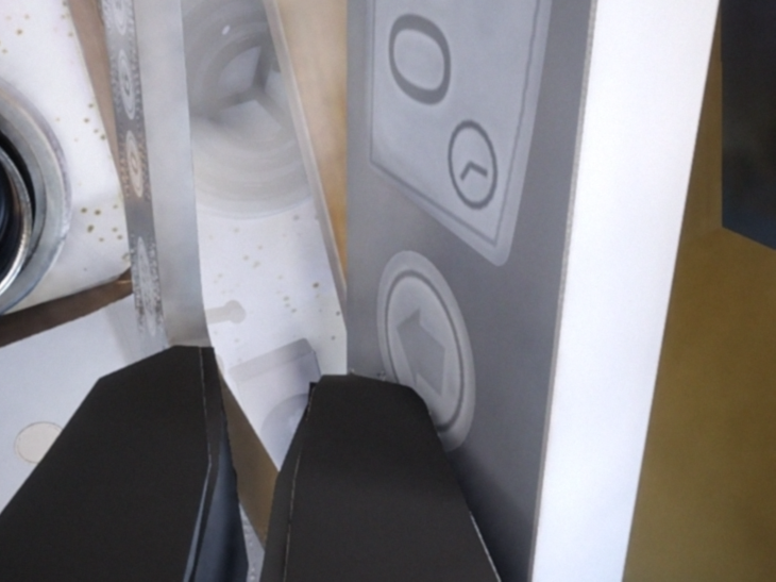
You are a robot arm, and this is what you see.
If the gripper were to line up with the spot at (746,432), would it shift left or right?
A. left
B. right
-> B
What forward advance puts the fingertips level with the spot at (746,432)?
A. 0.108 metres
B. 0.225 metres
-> A
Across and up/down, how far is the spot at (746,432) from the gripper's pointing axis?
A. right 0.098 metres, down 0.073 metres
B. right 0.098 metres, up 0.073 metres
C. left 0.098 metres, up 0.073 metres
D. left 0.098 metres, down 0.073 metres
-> A
